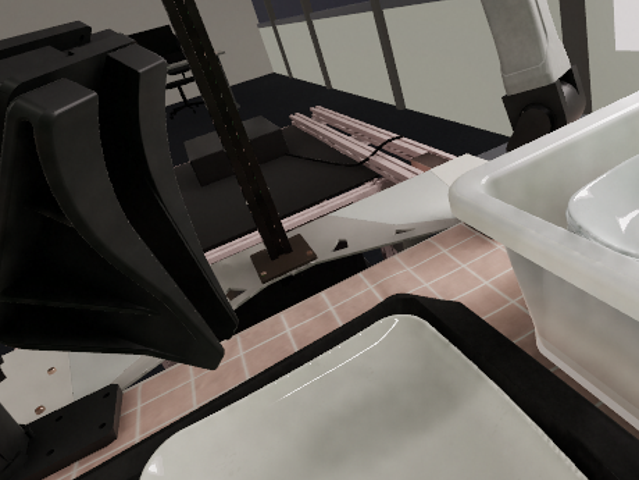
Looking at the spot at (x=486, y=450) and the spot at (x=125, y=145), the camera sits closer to the spot at (x=125, y=145).
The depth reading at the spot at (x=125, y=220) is 6.7 in.
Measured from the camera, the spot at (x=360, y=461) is 12.6 in away.
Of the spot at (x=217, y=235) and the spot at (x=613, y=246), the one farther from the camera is the spot at (x=217, y=235).
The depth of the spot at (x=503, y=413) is 11.7 in.
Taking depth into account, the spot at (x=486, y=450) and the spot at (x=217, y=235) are 26.2 in apart.
